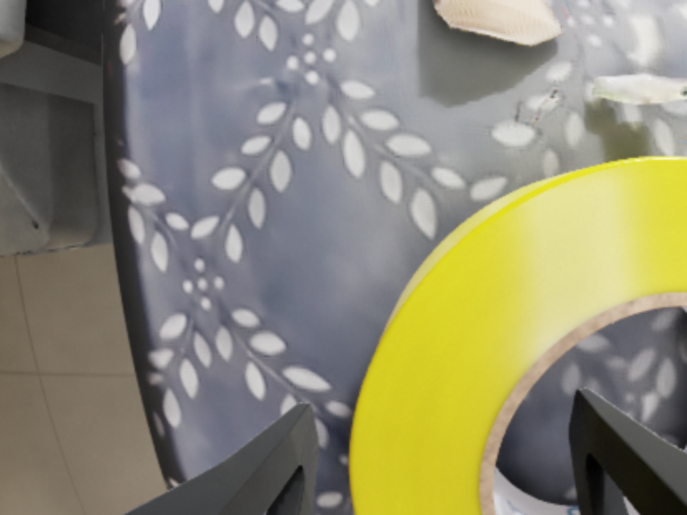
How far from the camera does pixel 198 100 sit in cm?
15.0

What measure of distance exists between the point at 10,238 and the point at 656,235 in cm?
70.6

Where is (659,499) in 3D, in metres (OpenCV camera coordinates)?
(0.043, 0.035, 0.056)

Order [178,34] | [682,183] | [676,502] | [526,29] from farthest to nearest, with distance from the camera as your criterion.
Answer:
[178,34] → [526,29] → [682,183] → [676,502]

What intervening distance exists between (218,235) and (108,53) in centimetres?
7.6

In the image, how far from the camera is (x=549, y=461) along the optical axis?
5.47 inches

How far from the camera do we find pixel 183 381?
16.0 centimetres

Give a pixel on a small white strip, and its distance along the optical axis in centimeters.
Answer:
[639, 95], 11.7 centimeters

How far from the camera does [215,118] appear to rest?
0.150 meters

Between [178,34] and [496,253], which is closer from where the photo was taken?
[496,253]

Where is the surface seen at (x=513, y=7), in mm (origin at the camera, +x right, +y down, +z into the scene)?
(47, -71, 127)

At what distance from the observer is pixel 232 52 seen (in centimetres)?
14.7

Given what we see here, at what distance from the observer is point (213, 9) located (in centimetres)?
14.7

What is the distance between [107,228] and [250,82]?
0.615 meters

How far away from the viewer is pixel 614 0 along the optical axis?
12.4cm

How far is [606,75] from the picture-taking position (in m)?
0.126

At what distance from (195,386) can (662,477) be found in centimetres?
13.8

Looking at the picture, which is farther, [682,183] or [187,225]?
[187,225]
